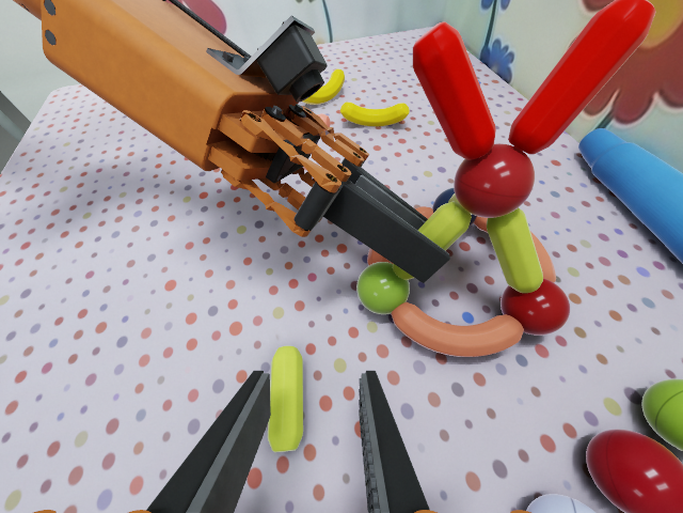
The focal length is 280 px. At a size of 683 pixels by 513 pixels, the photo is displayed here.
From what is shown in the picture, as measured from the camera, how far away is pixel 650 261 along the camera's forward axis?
0.213 m

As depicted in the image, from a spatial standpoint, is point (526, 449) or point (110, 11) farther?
point (526, 449)

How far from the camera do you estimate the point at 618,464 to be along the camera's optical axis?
0.124m

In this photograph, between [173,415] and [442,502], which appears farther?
[173,415]

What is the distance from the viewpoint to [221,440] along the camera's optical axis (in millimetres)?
83

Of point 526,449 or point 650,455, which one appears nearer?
point 650,455

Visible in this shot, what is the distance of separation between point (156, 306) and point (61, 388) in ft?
0.225

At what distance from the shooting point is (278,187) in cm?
14.9

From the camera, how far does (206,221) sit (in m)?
0.256

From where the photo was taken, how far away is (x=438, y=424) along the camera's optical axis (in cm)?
15.9

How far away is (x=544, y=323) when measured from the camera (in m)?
0.157

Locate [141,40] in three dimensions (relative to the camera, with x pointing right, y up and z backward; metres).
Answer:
(-0.078, 0.085, -0.111)

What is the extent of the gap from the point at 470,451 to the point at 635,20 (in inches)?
7.61

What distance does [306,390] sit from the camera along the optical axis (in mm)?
172

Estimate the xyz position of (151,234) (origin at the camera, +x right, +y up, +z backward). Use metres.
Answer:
(-0.168, 0.019, -0.250)

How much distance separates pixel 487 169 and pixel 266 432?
17.8cm

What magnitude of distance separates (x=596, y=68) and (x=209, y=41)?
174mm
